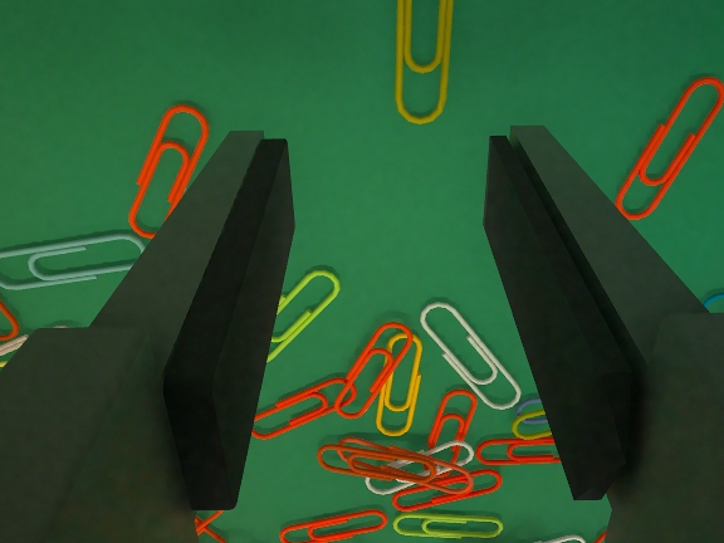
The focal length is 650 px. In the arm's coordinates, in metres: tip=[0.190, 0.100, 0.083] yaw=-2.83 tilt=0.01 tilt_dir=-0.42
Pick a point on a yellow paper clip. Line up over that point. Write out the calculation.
Yellow paper clip: at (404, 32)
Where the gripper would land: (384, 105)
Offset right in the image: about 0.004 m
Offset up in the image: about 0.012 m
Image right, in the arm's axes = (cos(yaw), sin(yaw)) = (cos(-2.83), sin(-2.83)) = (-0.952, -0.307)
Image up, in the arm's axes = (-sin(yaw), cos(yaw)) = (0.307, -0.952)
Move = offset right * image right + offset up * image up = 0.004 * (-0.952, -0.307) + 0.012 * (0.307, -0.952) = (0.000, -0.013) m
Target = tip + move = (0.190, 0.100) + (0.000, -0.013) = (0.190, 0.087) m
Length of the move = sqrt(0.000^2 + (-0.013)^2) = 0.013 m
Lined up to begin with (within 0.02 m)? 0.013 < 0.02, so yes
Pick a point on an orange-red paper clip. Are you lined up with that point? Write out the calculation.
Orange-red paper clip: at (459, 433)
Where the gripper would land: (384, 105)
Offset right in the image: about 0.016 m
Offset up in the image: about -0.074 m
Image right, in the arm's axes = (cos(yaw), sin(yaw)) = (cos(-2.83), sin(-2.83)) = (-0.952, -0.307)
Image up, in the arm's axes = (-sin(yaw), cos(yaw)) = (0.307, -0.952)
Move = offset right * image right + offset up * image up = 0.016 * (-0.952, -0.307) + (-0.074) * (0.307, -0.952) = (-0.038, 0.066) m
Target = tip + move = (0.190, 0.100) + (-0.038, 0.066) = (0.152, 0.166) m
Length of the move = sqrt((-0.038)^2 + 0.066^2) = 0.076 m
Lined up (within 0.02 m)? 0.076 >= 0.02, so no
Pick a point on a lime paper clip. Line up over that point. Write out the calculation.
Lime paper clip: at (440, 517)
Where the gripper would land: (384, 105)
Offset right in the image: about 0.013 m
Offset up in the image: about -0.103 m
Image right, in the arm's axes = (cos(yaw), sin(yaw)) = (cos(-2.83), sin(-2.83)) = (-0.952, -0.307)
Image up, in the arm's axes = (-sin(yaw), cos(yaw)) = (0.307, -0.952)
Move = offset right * image right + offset up * image up = 0.013 * (-0.952, -0.307) + (-0.103) * (0.307, -0.952) = (-0.044, 0.094) m
Target = tip + move = (0.190, 0.100) + (-0.044, 0.094) = (0.146, 0.194) m
Length of the move = sqrt((-0.044)^2 + 0.094^2) = 0.104 m
Lined up to begin with (within 0.02 m)? 0.104 >= 0.02, so no
